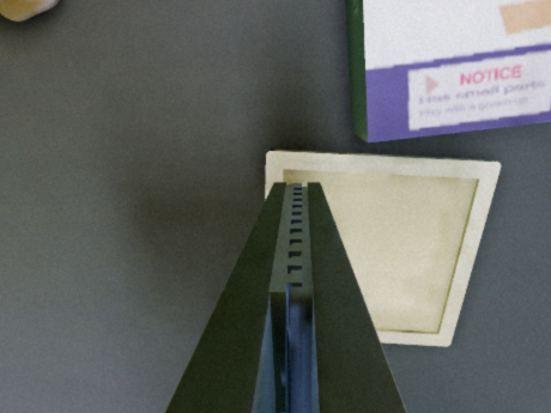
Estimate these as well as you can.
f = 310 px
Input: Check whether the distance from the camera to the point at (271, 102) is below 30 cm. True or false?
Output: true
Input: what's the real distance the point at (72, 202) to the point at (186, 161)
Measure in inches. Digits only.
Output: 2.6
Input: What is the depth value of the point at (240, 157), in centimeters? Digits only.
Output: 15.0
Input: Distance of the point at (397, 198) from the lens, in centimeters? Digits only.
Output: 14.8
